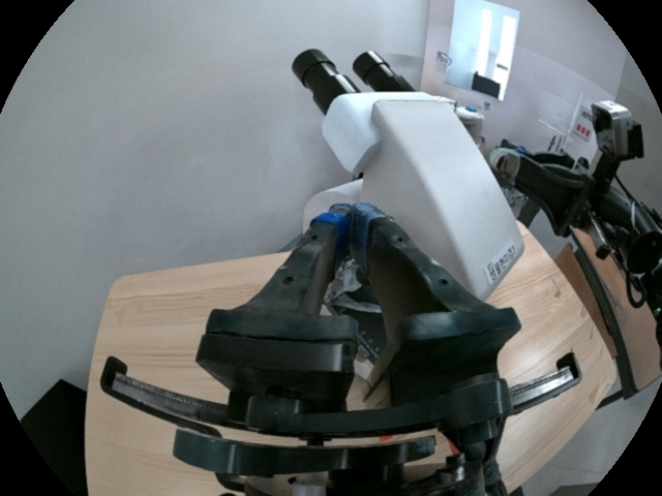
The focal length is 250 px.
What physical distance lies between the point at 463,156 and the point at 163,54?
33.41 inches

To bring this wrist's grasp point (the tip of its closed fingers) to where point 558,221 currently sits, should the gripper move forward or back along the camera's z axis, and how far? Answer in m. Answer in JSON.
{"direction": "forward", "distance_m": 0.026}

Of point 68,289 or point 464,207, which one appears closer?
point 464,207

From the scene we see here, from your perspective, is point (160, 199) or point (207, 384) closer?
point (207, 384)

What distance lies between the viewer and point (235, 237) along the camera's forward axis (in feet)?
3.672

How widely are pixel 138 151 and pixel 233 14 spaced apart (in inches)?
22.39

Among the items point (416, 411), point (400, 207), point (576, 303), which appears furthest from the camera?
point (576, 303)

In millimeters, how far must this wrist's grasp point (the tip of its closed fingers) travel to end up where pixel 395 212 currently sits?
39

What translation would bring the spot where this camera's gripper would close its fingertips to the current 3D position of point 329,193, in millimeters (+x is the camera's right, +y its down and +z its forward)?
(-10, -31, 105)

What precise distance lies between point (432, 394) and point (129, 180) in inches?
35.15

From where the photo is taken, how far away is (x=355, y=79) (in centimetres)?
122.1

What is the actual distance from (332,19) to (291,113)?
1.839ft

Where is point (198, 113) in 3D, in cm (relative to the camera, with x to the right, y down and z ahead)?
(-45.6, -46.4, 67.1)

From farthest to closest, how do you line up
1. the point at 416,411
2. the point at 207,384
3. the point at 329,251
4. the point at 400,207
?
the point at 207,384 > the point at 400,207 > the point at 329,251 > the point at 416,411

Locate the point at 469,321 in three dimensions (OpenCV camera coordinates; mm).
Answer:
(27, 14, 41)

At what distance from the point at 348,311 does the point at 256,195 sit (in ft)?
3.287

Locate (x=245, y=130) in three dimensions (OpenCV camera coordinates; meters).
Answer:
(-0.344, -0.473, 0.874)

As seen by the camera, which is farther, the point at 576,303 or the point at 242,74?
the point at 242,74

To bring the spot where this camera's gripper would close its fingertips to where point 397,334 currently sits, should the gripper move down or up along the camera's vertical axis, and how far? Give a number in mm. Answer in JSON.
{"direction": "down", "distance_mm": 37}

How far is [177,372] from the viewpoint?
329 millimetres

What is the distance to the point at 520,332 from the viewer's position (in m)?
0.384

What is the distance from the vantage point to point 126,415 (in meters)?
0.251

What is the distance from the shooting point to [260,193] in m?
1.122

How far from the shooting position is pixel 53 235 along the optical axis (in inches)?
15.69

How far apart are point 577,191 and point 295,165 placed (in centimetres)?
123.1

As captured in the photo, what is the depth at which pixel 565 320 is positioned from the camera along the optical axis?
38.6cm

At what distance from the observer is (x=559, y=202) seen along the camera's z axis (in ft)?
0.460
